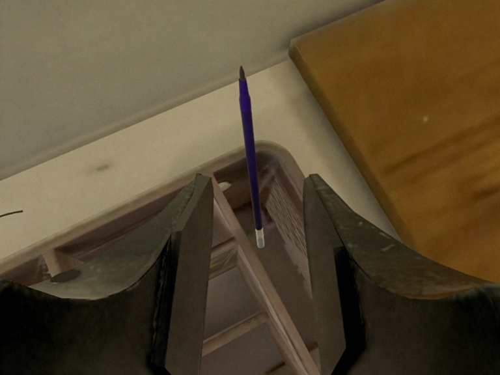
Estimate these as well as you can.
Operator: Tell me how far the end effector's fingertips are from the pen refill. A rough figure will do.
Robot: 3 centimeters.
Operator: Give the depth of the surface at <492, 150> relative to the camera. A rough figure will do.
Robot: 26 centimeters.
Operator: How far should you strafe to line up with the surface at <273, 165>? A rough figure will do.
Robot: Right: 1 centimeter.
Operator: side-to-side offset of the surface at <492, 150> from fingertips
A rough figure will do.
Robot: Right: 14 centimeters.
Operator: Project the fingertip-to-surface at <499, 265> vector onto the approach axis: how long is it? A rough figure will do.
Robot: 1 centimeter.
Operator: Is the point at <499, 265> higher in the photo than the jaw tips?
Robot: No.
